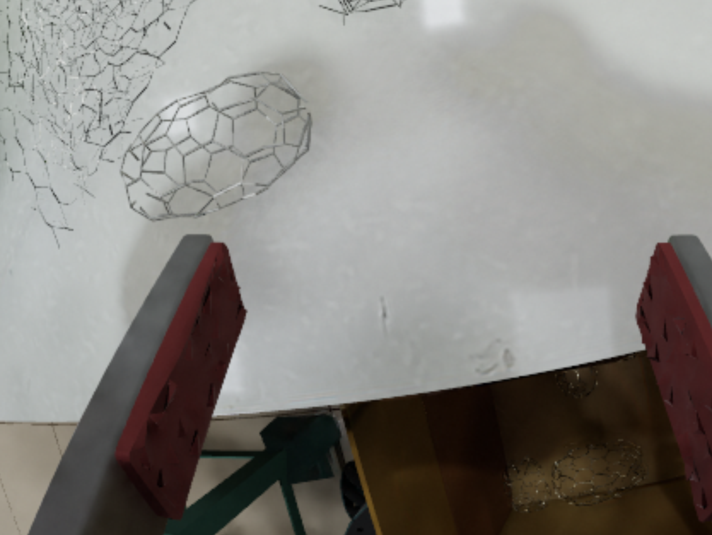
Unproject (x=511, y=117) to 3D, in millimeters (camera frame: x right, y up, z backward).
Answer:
(50, 48, -168)

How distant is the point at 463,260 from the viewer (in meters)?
0.177

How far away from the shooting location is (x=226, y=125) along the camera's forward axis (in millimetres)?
208

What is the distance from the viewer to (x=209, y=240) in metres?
0.086

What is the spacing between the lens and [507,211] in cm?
17.1

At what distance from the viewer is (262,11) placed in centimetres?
20.0

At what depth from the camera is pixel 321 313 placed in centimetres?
19.8

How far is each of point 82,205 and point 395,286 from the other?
0.158 meters

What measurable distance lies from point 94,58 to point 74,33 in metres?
0.030

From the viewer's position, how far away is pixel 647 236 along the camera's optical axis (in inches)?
6.09

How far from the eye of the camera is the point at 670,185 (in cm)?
15.1

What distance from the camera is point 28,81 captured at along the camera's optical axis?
0.847 ft

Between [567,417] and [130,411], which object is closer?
[130,411]

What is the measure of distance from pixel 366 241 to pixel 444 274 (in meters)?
0.029

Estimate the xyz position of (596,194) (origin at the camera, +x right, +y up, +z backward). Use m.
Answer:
(0.075, 0.022, -0.160)

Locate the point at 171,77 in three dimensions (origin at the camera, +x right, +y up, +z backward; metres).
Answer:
(-0.081, 0.078, -0.218)

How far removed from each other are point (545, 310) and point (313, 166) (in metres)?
0.094

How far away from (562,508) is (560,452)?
0.197 feet

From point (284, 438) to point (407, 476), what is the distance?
2.648 feet
